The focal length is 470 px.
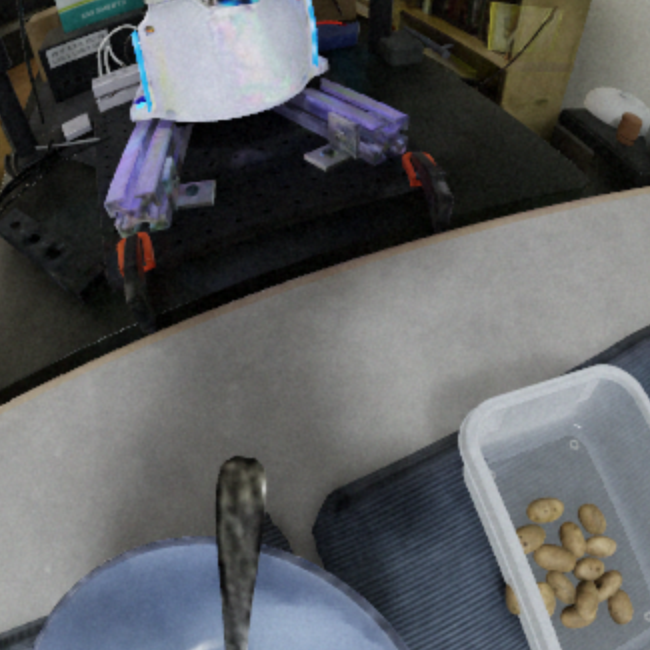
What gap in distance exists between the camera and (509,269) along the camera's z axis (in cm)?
31.6

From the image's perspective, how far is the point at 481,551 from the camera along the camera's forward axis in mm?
200

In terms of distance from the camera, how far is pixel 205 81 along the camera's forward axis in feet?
1.121

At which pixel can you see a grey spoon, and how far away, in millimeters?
(235, 501), 140 millimeters

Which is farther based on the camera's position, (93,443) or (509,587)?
(93,443)

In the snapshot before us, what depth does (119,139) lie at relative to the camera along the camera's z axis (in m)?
0.489

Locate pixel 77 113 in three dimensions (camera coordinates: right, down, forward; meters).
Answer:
(-0.363, -0.326, 0.586)

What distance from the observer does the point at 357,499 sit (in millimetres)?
220

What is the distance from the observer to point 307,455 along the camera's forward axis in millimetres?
240

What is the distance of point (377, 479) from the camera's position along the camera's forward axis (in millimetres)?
225

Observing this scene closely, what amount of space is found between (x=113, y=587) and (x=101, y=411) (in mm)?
138

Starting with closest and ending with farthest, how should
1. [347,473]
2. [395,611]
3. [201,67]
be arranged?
[395,611] < [347,473] < [201,67]

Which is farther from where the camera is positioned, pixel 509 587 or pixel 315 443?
pixel 315 443

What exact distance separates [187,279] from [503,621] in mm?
312

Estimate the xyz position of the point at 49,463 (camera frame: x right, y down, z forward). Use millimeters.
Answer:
(-170, 76, 244)

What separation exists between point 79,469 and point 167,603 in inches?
4.44

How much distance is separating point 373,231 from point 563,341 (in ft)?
0.565

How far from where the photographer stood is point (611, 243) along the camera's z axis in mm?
336
